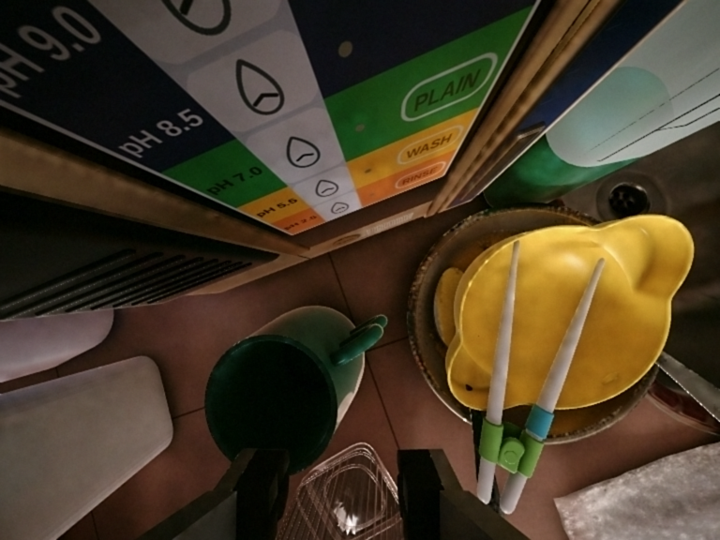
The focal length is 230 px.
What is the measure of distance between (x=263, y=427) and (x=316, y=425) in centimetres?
3.1

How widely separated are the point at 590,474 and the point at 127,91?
0.310 m

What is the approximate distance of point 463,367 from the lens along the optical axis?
16.3cm

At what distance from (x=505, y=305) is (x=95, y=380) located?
0.294 meters

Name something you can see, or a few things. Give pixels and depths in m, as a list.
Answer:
- white training chopsticks [502,442]: 0.136 m
- metal utensil [672,366]: 0.143 m

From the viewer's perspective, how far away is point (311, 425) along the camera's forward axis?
148 millimetres

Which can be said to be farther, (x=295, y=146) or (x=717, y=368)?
(x=717, y=368)

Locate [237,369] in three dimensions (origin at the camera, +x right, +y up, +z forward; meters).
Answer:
(-0.073, -0.060, 0.140)

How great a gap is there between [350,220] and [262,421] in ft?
0.440

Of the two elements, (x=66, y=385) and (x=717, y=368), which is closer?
(x=66, y=385)

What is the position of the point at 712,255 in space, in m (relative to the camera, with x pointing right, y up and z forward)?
(0.469, 0.019, 0.311)

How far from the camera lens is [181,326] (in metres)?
0.220

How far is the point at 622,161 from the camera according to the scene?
11.4 cm

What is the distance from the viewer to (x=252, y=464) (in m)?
0.068

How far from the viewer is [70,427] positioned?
0.499 ft

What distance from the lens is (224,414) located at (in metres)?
0.125

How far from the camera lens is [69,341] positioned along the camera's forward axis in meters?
0.195

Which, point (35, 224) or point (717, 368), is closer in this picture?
point (35, 224)
